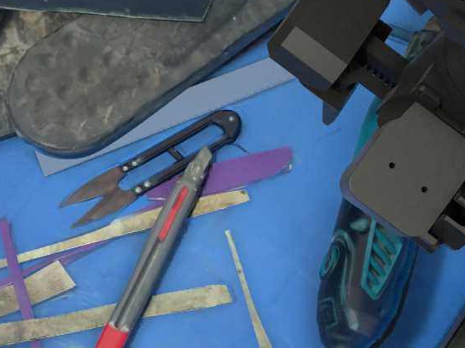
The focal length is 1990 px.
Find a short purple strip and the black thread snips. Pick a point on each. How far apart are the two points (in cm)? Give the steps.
Short purple strip: pixel (244, 170), depth ≈ 118.7 cm
Black thread snips: pixel (233, 122), depth ≈ 119.4 cm
Offset in the image plane ≈ 2.9 cm
Depth offset = 119.4 − 118.7 = 0.7 cm
Straight-line distance = √(offset in the image plane² + depth offset²) = √(2.9² + 0.7²) = 3.0 cm
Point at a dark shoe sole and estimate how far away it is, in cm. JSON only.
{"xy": [73, 65], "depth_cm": 118.1}
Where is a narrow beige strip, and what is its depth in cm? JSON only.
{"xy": [152, 215], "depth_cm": 117.5}
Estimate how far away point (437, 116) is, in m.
0.99
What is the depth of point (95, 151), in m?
1.18
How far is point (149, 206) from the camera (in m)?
1.18
